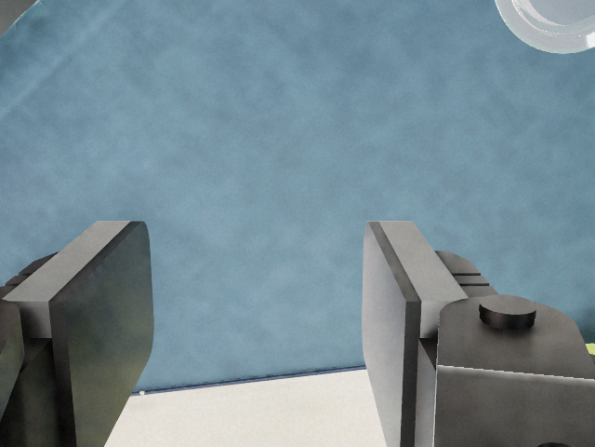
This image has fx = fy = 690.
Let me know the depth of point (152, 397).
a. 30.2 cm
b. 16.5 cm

a

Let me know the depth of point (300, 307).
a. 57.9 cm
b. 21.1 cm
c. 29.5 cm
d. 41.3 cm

c

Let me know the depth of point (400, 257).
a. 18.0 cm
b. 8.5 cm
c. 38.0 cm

b

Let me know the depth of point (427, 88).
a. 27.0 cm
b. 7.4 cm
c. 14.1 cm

a

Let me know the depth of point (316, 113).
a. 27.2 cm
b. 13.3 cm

a

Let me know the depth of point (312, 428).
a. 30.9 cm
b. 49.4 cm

a

